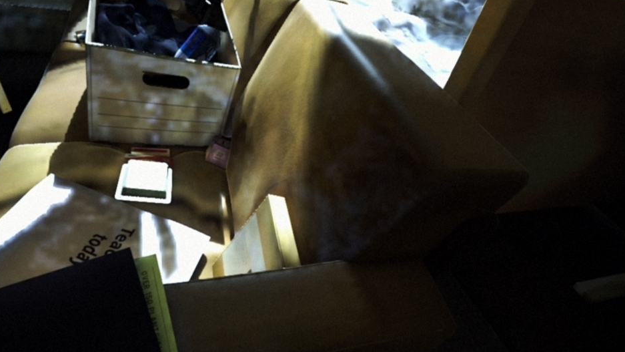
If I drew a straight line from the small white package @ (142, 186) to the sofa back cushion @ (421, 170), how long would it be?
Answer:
57.6 centimeters.
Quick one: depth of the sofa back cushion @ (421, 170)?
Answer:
40.9 centimeters.
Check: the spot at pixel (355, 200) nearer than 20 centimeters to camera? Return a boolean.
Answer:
False
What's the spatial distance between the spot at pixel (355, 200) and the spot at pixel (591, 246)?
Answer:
182.9 centimeters.
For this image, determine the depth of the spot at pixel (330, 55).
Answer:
59.6 centimeters.
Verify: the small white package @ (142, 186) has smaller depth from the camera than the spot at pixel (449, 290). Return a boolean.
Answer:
True
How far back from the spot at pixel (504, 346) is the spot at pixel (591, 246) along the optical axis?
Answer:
52.2 centimeters.
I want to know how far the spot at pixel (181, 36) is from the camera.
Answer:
100.1 centimeters.
